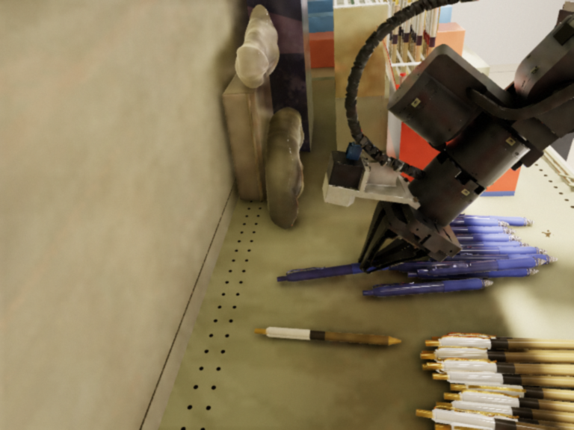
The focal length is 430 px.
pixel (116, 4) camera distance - 30.9 cm
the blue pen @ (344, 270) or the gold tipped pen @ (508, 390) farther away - The blue pen
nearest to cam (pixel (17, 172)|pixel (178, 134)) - Pixel (17, 172)
